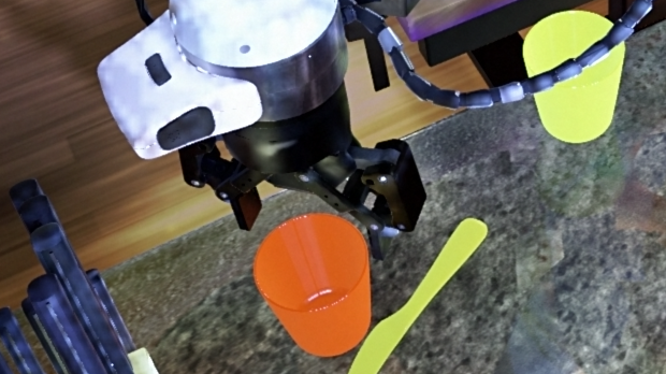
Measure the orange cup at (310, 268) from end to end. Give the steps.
Real size ≈ 9.9 cm
Opposite edges: (308, 214), (315, 355)
Size in pixels = √((315 − 308)² + (355 − 214)²) = 141 px
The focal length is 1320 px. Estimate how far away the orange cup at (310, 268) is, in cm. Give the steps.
Distance from the camera = focal length × real size ÷ size in pixels = 1320 × 9.9 ÷ 141 = 92.7 cm
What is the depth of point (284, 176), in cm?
79.8
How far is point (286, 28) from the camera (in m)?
0.663
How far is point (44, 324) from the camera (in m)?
0.614
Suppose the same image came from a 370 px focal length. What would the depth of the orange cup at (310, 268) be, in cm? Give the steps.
Distance from the camera = focal length × real size ÷ size in pixels = 370 × 9.9 ÷ 141 = 26.0 cm
